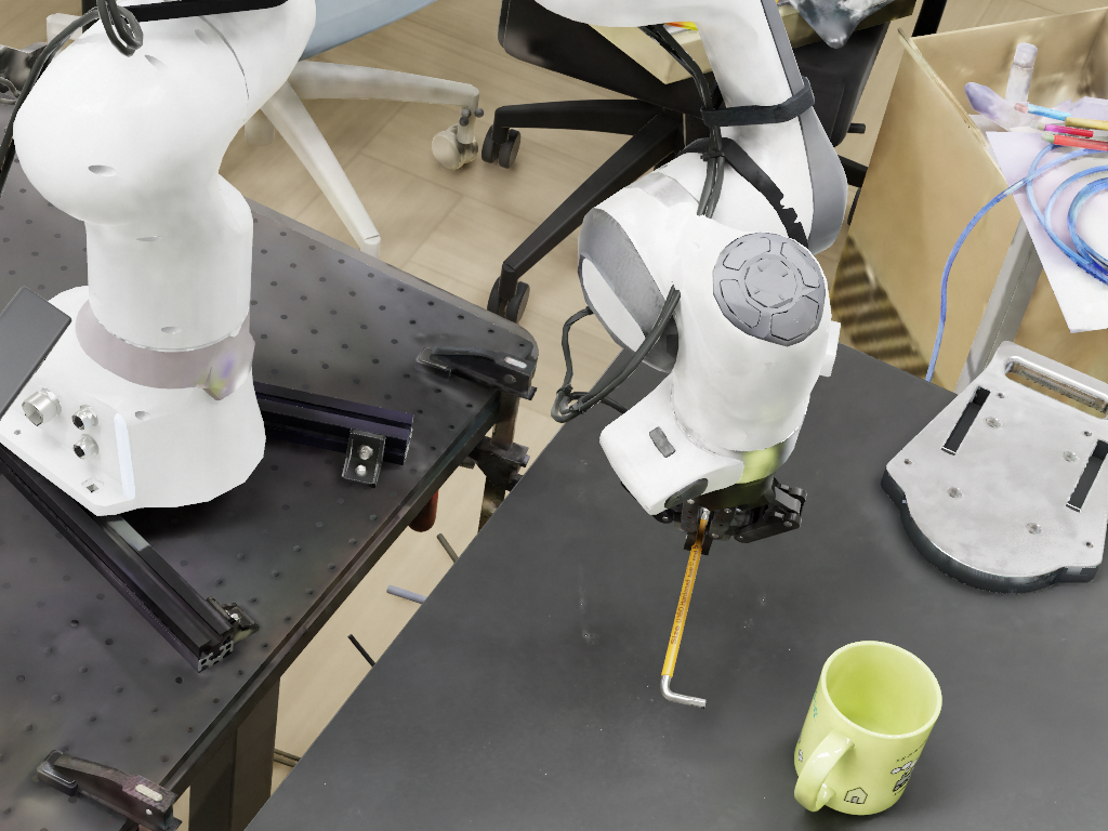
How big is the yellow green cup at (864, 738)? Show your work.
True size ≈ 12.5 cm
Opposite edges: (839, 811), (896, 646)
Size in the image = sqrt((896 - 839)^2 + (811 - 646)^2) = 175 px
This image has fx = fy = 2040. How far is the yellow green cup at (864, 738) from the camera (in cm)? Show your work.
Depth = focal length * true size / size in the image = 2040 * 12.5 / 175 = 145.7 cm
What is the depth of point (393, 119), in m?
3.233
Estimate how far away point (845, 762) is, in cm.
142.0
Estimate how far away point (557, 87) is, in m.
3.357
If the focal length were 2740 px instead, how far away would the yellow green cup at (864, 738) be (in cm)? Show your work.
Depth = focal length * true size / size in the image = 2740 * 12.5 / 175 = 195.7 cm
